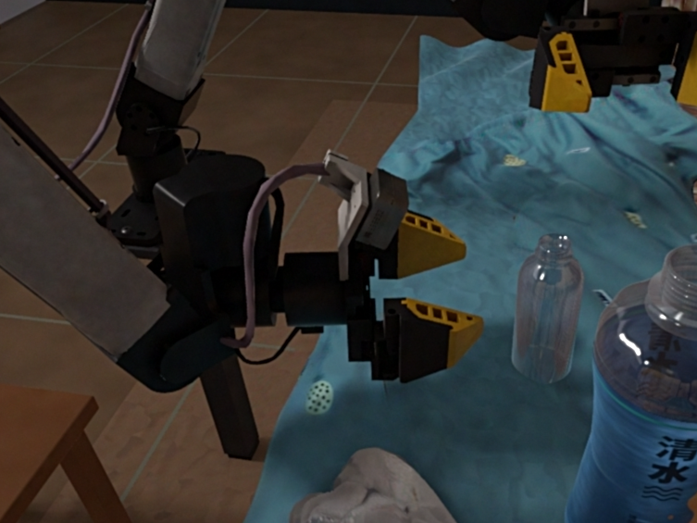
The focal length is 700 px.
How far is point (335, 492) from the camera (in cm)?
46.9
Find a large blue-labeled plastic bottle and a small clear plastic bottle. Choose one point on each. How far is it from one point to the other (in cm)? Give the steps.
Large blue-labeled plastic bottle: pixel (691, 374), depth ≈ 32.2 cm
Small clear plastic bottle: pixel (538, 313), depth ≈ 54.8 cm
Difference in the image plane ≈ 4.6 cm
Depth difference = 54.8 − 32.2 = 22.6 cm
Distance = √(difference in the image plane² + depth difference²) = √(4.6² + 22.6²) = 23.1 cm
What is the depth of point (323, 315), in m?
0.519
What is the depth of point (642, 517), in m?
0.396
